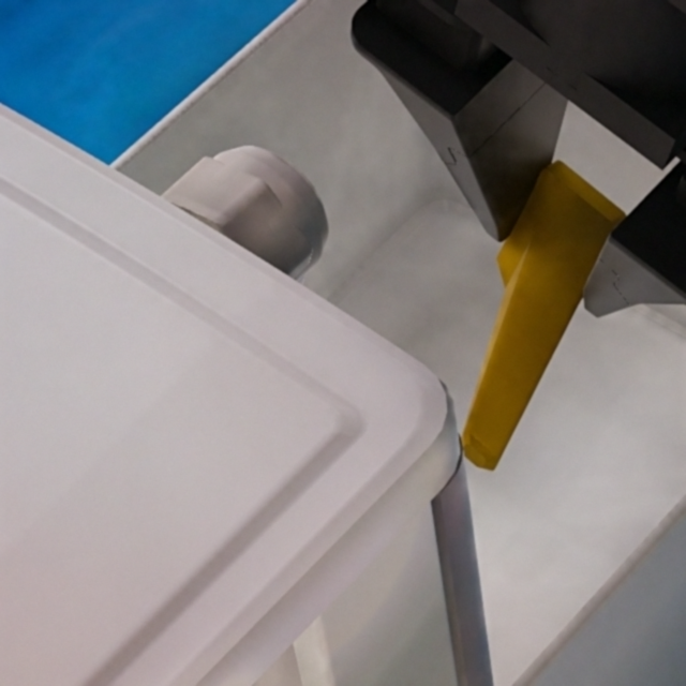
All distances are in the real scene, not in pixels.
The distance of the spot at (42, 179) from the spot at (438, 432) is about 9 cm.
Looking at the spot at (477, 124) and the spot at (170, 223), what sits nearer the lens is the spot at (170, 223).
Seen from the camera, the spot at (42, 179) lies at a depth of 44 cm.
